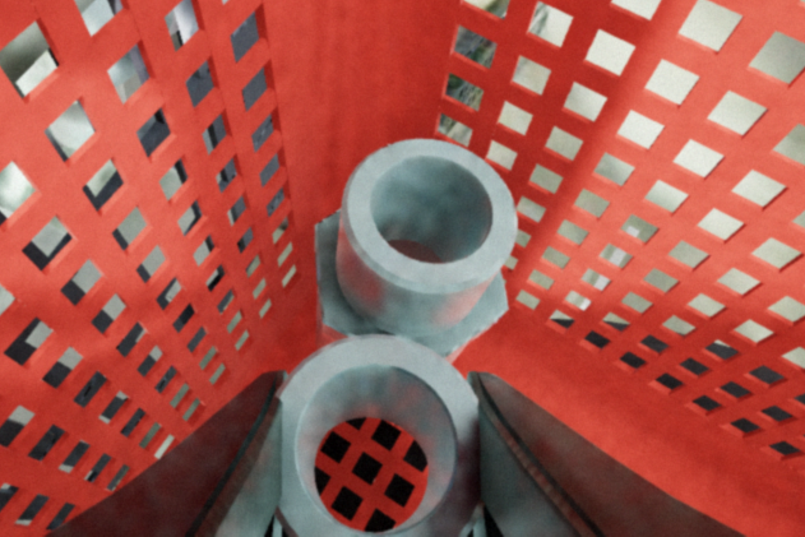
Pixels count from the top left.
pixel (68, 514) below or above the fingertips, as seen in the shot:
Below.
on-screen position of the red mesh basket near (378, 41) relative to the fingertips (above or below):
Above.
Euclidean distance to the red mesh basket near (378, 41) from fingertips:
5.5 centimetres.
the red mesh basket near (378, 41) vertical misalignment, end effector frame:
4.5 centimetres up.
